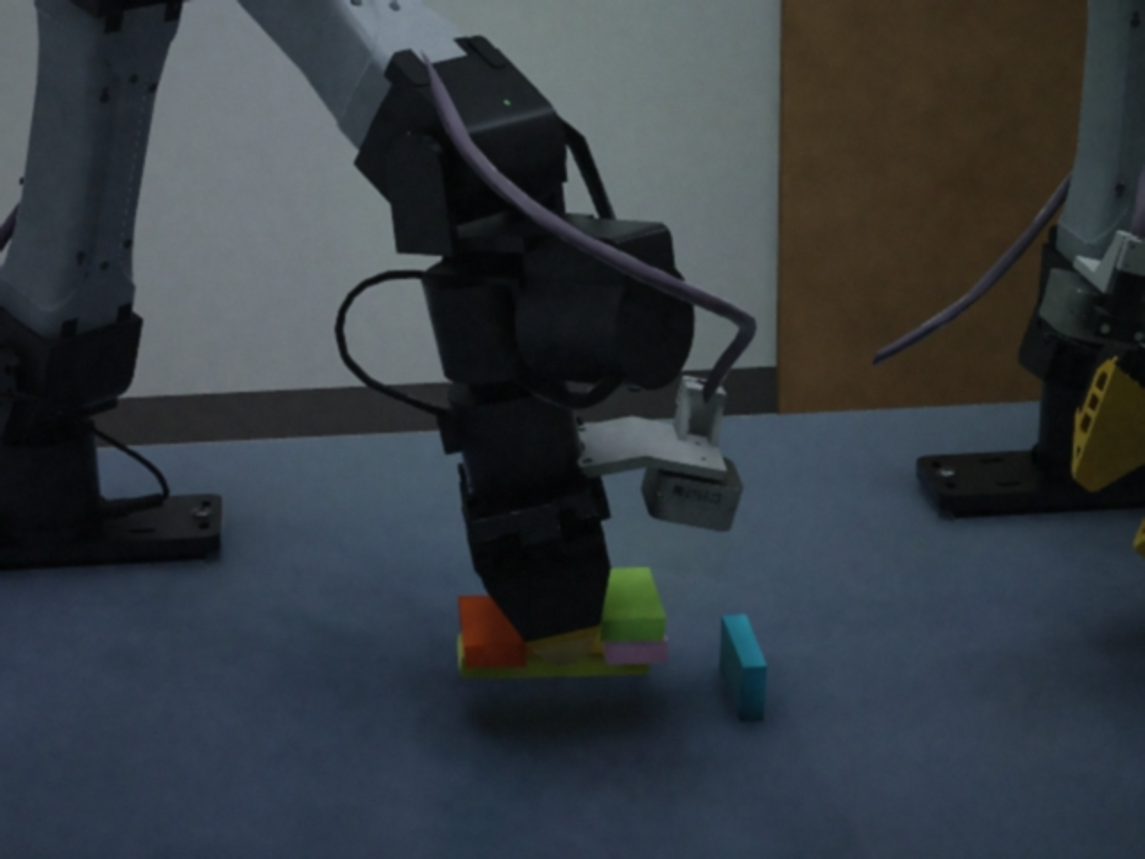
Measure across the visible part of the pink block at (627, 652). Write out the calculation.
Real size: about 3.0 cm
Endpoints: (604, 655), (667, 648)
Apparent size = sqrt((667 - 604)^2 + (655 - 648)^2) = 63 px
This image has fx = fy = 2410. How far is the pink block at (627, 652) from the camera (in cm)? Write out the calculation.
Depth = focal length * real size / apparent size = 2410 * 3.0 / 63 = 114.8 cm
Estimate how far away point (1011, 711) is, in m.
1.184
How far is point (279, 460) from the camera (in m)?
1.539
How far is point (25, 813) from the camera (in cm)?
110.1
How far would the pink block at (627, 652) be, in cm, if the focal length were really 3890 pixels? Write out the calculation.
Depth = focal length * real size / apparent size = 3890 * 3.0 / 63 = 185.2 cm
